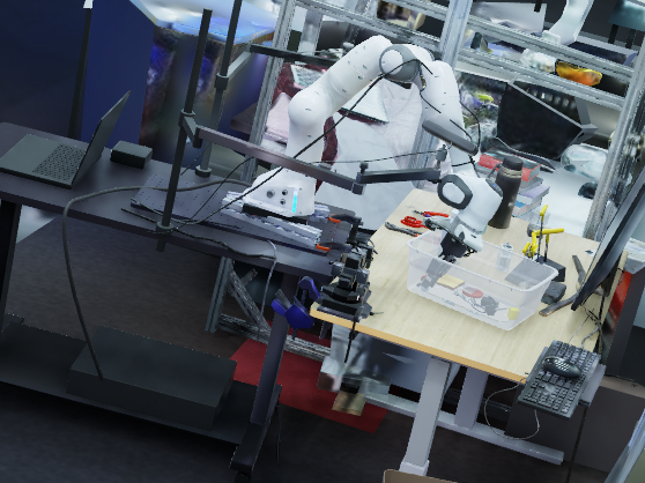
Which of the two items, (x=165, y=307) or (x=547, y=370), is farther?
(x=165, y=307)

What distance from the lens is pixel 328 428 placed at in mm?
5413

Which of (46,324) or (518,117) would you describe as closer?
(46,324)

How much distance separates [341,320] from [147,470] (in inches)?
38.32

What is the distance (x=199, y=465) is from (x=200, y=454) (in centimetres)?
6.6

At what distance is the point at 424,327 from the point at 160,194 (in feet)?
3.309

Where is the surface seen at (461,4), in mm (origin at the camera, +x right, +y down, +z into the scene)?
(460, -785, 5273)

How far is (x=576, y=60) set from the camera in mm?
5433

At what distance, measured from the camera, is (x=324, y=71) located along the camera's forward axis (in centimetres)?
610.4

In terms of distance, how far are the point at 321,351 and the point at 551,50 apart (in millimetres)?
1368

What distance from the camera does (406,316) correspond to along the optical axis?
4424mm

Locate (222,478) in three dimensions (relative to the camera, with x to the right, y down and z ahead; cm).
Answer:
(-31.2, 74.0, 496.4)

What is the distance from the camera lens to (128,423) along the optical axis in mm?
5165

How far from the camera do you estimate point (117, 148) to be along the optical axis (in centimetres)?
509.5

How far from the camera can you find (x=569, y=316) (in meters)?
4.665

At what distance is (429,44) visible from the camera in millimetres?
5669

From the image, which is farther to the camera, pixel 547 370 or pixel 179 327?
pixel 179 327
